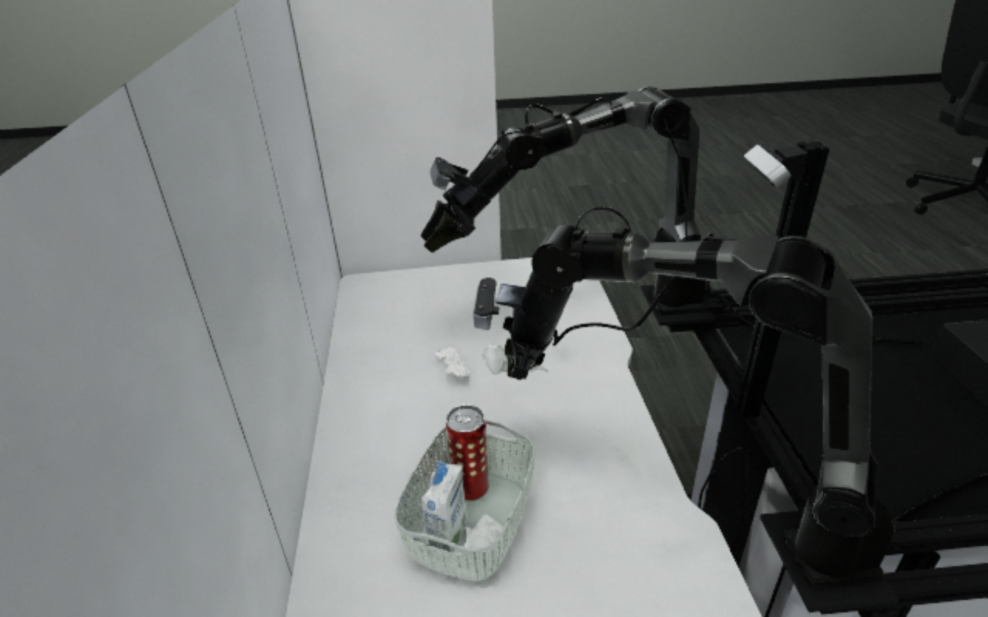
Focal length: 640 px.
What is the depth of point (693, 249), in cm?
68.4
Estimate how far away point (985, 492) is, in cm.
95.4
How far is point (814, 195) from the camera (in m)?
0.877
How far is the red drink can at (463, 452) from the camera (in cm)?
90.9
